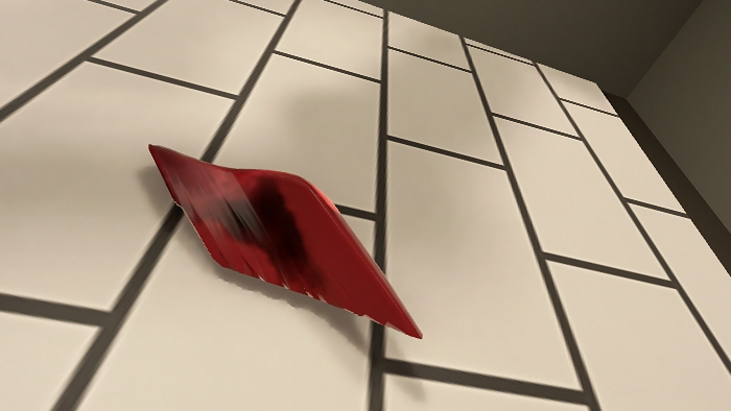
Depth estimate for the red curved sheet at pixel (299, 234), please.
0.115 m
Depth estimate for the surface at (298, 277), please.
0.114 m
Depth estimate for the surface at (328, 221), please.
0.109 m
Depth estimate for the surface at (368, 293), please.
0.102 m
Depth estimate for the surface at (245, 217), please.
0.120 m
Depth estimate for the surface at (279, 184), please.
0.120 m
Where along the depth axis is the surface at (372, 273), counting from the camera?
0.101 m
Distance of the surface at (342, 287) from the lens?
0.107 m
